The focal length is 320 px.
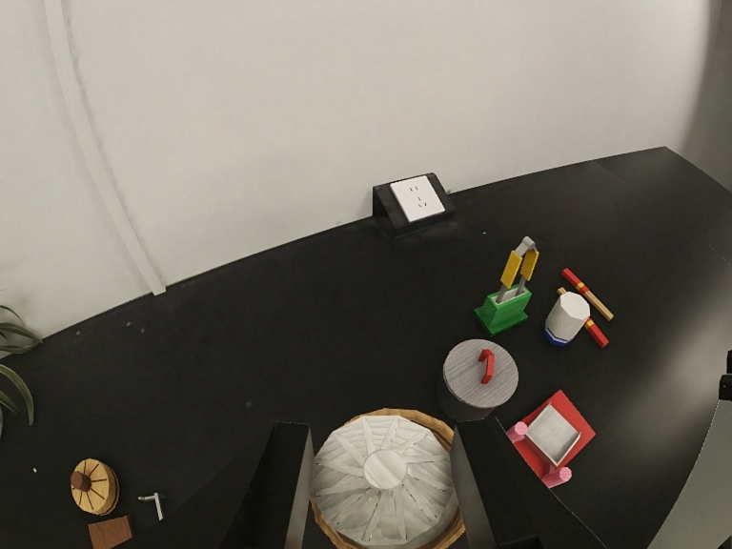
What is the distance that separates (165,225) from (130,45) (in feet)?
0.932

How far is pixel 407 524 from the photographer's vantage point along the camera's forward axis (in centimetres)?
7.1

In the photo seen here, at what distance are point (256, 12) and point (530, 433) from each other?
24.67 inches

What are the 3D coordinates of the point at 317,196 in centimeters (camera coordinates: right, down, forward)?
(-8.6, -13.9, 55.7)

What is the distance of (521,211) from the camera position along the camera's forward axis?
67.4cm

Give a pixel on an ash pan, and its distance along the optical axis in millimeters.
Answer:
(545,432), 300 millimeters

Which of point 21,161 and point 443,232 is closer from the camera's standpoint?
point 21,161

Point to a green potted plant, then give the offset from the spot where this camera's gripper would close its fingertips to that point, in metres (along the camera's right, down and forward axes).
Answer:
(7, 325), offset (-0.684, 0.043, 0.231)

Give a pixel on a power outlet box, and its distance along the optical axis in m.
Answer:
(416, 214), 0.590 m

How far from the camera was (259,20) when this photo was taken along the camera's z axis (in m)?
0.317

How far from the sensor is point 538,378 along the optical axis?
379 mm

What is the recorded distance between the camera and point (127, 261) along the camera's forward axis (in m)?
0.434

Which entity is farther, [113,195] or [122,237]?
[122,237]

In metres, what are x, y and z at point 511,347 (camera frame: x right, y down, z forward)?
(0.208, 0.104, 0.418)

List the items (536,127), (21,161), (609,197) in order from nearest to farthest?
1. (21,161)
2. (536,127)
3. (609,197)

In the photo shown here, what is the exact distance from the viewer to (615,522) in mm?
217

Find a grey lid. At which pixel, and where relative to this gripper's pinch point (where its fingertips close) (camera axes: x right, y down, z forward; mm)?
[489, 378], offset (123, 54, 212)

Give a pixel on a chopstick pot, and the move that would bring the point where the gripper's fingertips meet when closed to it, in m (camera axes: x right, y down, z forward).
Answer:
(561, 315), offset (0.268, 0.004, 0.297)

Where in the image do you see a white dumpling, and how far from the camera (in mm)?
[391,490], 70 mm

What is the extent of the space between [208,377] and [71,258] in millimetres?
319

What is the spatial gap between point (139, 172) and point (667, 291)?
1.021 metres

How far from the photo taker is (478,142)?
656mm

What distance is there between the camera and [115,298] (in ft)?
1.503
